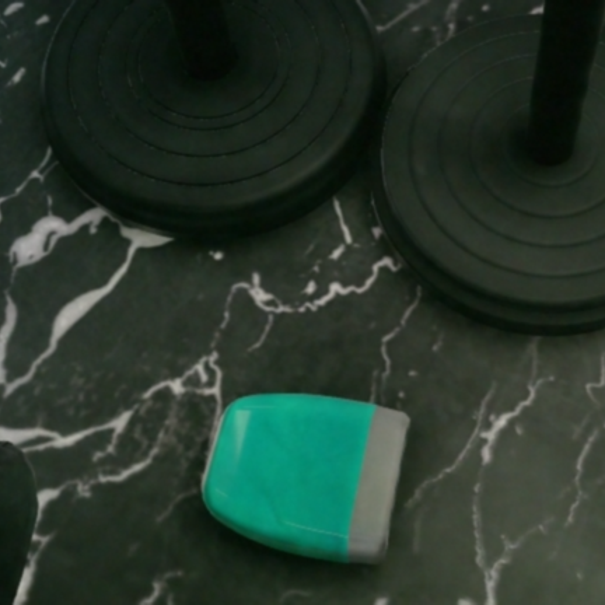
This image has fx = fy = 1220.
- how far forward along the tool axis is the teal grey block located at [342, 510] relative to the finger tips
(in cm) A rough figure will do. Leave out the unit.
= 9
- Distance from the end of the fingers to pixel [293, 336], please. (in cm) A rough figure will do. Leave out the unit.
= 24
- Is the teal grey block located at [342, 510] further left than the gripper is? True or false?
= True
